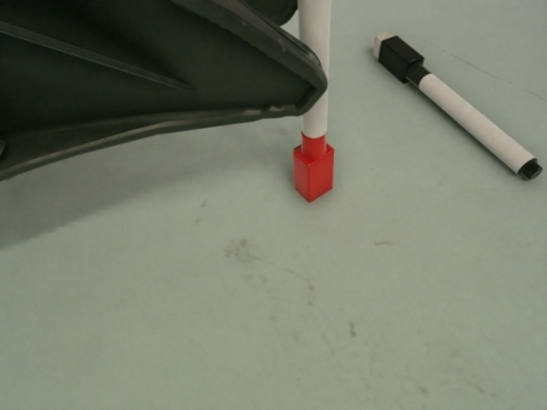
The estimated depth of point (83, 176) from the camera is 197 mm.
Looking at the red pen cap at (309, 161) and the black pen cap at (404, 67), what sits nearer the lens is the red pen cap.
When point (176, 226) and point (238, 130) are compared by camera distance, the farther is point (238, 130).
